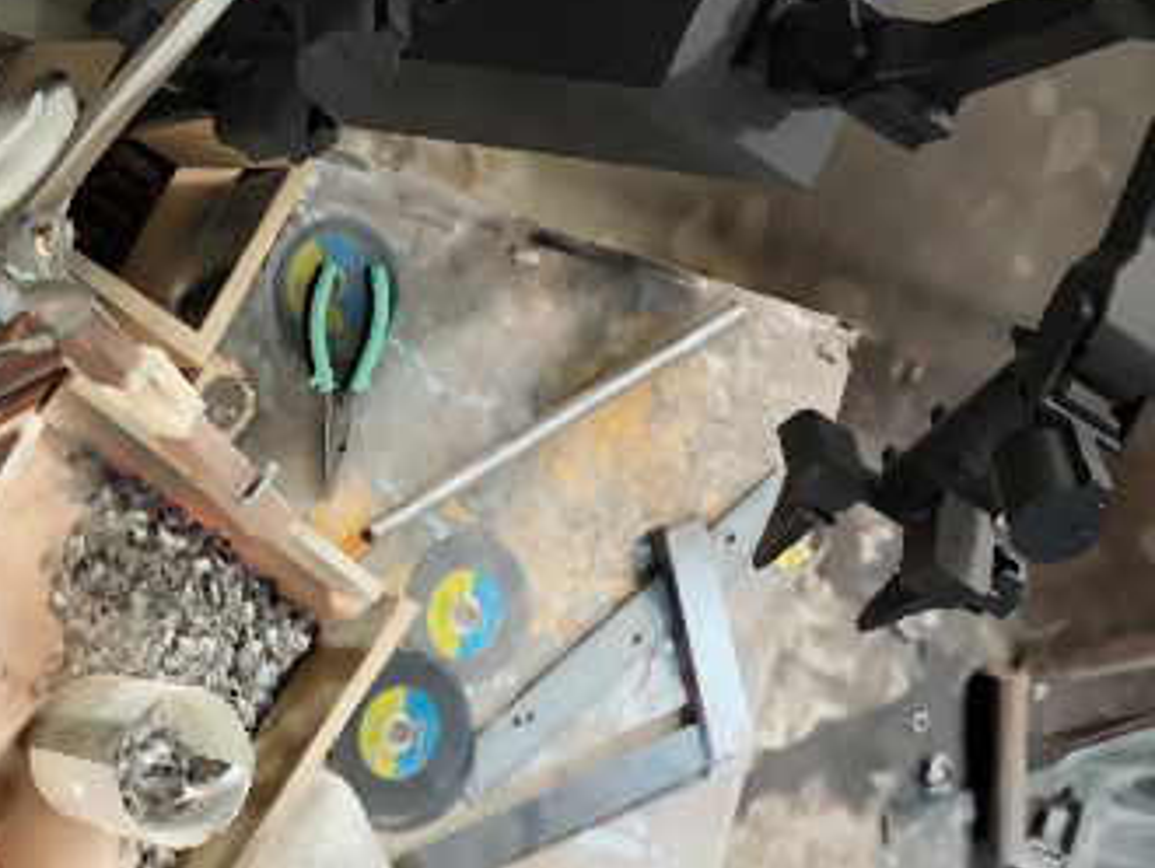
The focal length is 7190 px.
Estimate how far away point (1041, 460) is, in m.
4.219
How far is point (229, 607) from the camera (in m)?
4.469
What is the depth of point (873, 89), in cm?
449.2
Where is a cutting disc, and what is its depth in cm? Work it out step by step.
Position in the image: (498, 575)
Opposite edges: (434, 656), (508, 553)
Apparent span = sqrt((508 - 434)^2 + (656 - 553)^2) = 127 px
Physical span: about 8.3 cm
Distance from the camera = focal length * physical span / apparent span = 7190 * 8.3 / 127 = 469.9 cm
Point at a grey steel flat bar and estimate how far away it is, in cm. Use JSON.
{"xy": [498, 750], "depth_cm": 460.2}
